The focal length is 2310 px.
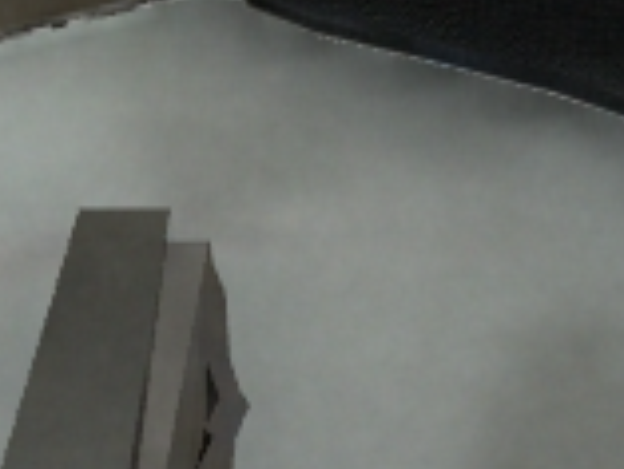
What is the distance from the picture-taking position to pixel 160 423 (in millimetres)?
103

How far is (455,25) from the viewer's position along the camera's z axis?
148mm

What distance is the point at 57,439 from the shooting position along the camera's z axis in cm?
10.3

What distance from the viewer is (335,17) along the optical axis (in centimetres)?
14.8

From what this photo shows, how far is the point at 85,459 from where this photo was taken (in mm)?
102

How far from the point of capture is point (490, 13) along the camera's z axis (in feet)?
0.483

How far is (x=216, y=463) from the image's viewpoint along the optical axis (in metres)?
0.112

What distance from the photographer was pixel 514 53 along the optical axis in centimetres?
14.7

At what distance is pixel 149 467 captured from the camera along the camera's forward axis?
0.102m
